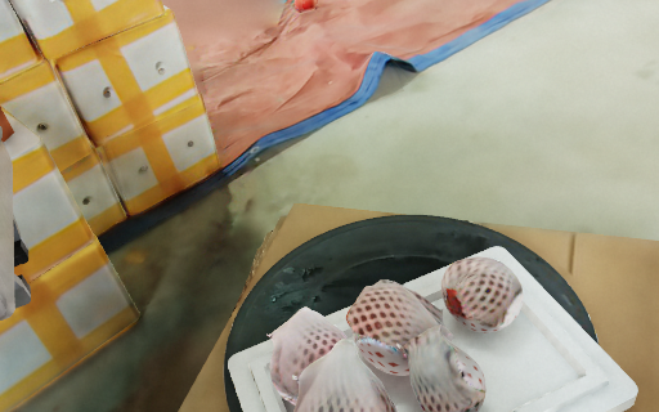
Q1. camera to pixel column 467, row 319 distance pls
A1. Maybe 58.7 centimeters.

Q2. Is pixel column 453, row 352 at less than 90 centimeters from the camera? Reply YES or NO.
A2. YES

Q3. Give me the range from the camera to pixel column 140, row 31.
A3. Roughly 101.7 centimeters.

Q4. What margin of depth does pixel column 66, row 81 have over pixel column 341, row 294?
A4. Something like 28.6 centimeters.

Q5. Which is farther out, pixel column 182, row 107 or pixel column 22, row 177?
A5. Pixel column 182, row 107 lies farther out.

